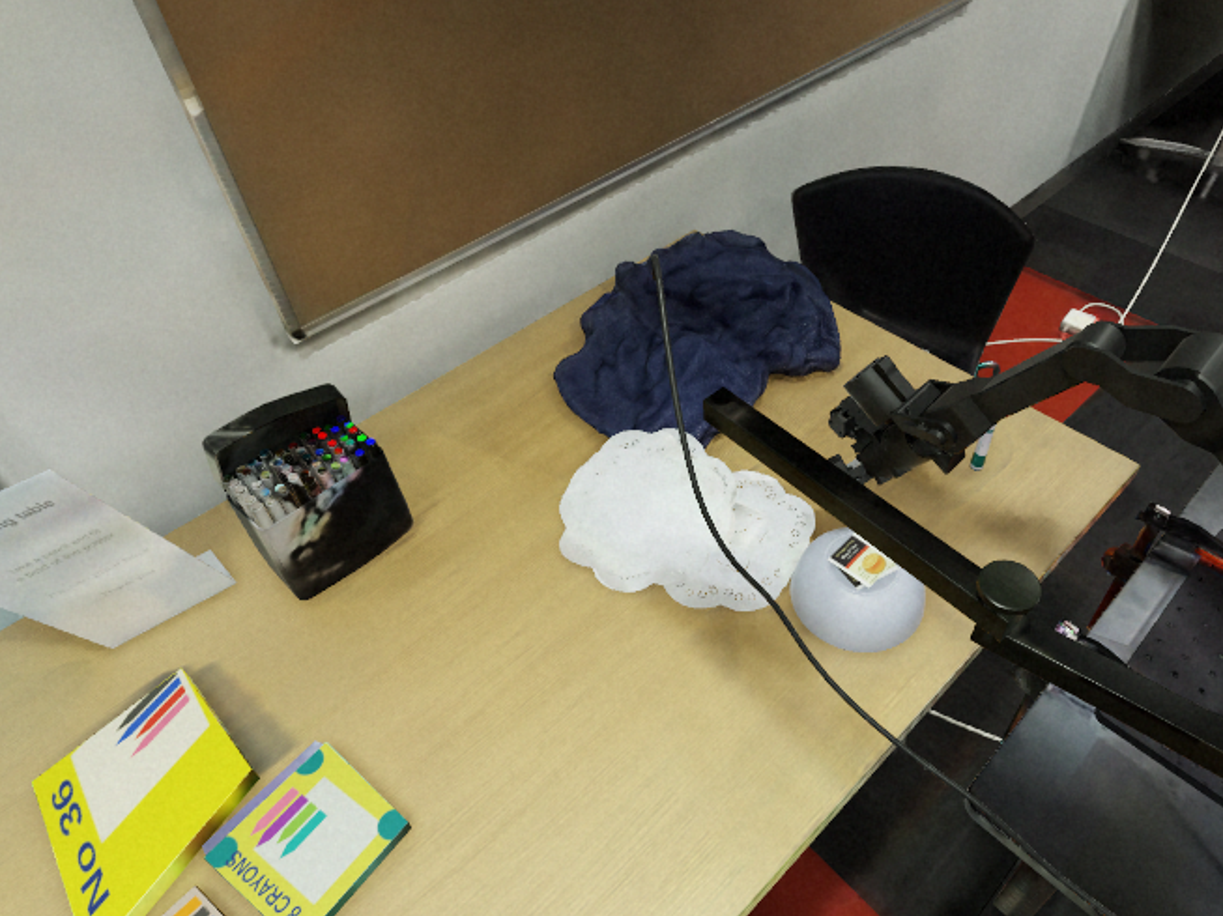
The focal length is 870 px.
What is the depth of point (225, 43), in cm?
101.0
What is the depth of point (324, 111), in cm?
112.9
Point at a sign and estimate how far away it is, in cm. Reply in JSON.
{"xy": [113, 597], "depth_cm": 108.9}
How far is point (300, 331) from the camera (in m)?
1.259
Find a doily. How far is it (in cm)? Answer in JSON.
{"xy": [662, 501], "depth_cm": 124.1}
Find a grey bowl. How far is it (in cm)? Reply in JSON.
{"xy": [840, 604], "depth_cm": 104.4}
